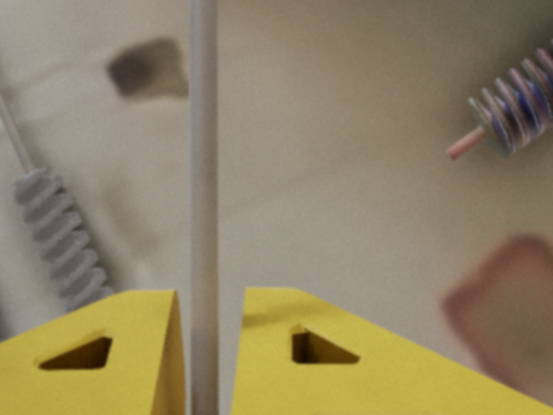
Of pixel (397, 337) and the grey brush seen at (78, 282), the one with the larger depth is the grey brush seen at (78, 282).
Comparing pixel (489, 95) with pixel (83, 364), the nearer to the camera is pixel (83, 364).
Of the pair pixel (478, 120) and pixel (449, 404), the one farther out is pixel (478, 120).
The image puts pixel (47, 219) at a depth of 19 cm.
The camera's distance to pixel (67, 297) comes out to 19 cm.
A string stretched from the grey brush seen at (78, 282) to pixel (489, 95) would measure 7 cm.
